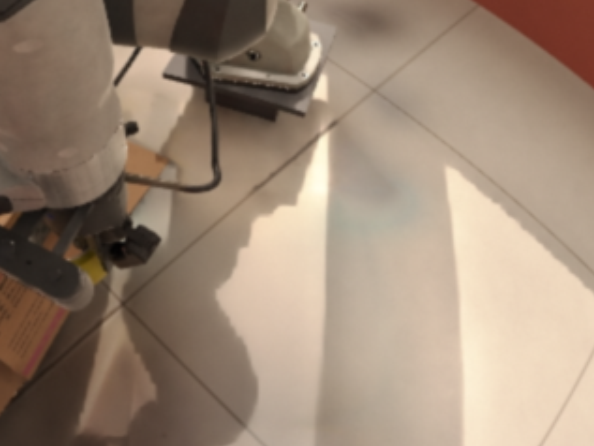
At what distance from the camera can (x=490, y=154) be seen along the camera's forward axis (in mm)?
957

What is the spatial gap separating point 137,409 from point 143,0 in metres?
0.538

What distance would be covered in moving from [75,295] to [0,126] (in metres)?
0.124

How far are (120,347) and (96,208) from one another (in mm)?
383

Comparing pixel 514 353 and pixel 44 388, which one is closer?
pixel 44 388

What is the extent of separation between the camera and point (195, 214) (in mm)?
804

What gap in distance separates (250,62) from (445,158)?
0.383 m

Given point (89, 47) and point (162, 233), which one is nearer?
point (89, 47)

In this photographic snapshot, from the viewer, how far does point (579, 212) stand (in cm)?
92.8

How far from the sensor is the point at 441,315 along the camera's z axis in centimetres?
78.0

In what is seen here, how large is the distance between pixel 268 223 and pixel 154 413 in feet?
1.082

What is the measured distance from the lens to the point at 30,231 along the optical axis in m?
0.330

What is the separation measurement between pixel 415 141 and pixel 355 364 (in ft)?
1.398

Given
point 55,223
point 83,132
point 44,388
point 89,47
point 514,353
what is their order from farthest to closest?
point 514,353
point 44,388
point 55,223
point 83,132
point 89,47

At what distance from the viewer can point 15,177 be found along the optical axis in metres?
0.299

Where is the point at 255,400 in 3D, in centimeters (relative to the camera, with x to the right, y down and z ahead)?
(-5.1, 23.4, 67.8)

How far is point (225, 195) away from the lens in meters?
0.828

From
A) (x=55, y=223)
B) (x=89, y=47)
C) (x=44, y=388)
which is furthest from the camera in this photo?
(x=44, y=388)

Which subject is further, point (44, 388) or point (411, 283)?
point (411, 283)

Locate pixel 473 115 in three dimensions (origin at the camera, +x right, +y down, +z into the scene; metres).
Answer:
(0.349, -0.213, 1.002)

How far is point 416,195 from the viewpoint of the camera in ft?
2.894

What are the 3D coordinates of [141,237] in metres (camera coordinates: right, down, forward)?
(-0.129, 0.011, 0.431)

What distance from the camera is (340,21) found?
3.561 ft
